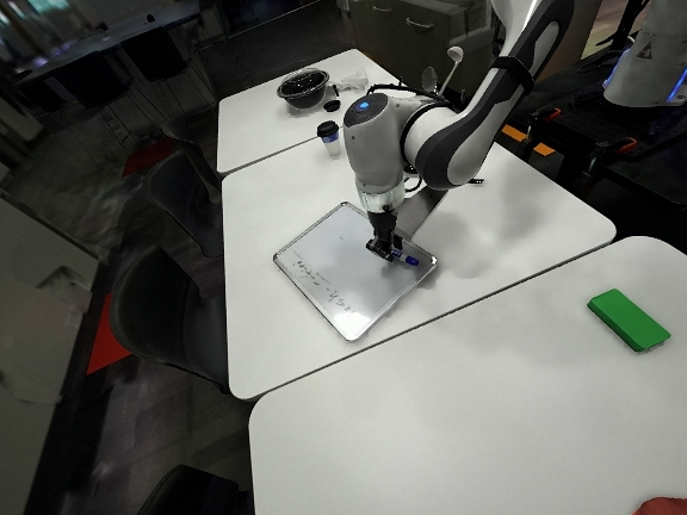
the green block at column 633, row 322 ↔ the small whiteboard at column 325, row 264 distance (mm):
612
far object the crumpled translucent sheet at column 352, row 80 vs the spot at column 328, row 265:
crumpled translucent sheet at column 352, row 80
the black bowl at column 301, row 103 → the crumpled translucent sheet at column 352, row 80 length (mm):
315
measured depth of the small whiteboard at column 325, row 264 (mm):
735
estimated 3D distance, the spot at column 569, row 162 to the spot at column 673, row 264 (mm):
418
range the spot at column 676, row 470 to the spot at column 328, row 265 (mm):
663
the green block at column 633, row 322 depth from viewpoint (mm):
470
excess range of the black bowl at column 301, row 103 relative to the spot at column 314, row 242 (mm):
522
